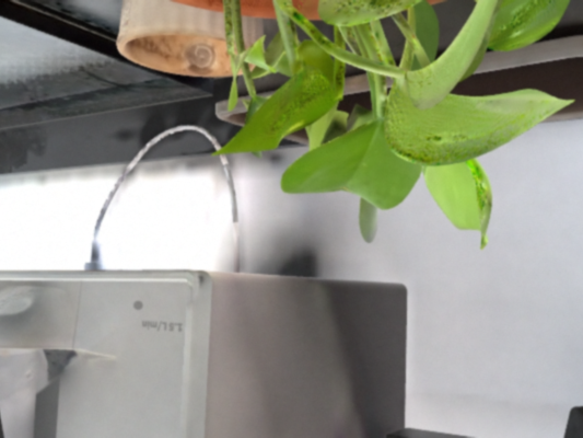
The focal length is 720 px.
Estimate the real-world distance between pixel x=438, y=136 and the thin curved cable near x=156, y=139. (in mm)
723 millimetres
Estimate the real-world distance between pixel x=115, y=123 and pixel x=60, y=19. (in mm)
286 millimetres
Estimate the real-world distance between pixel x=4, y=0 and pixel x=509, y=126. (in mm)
564 millimetres
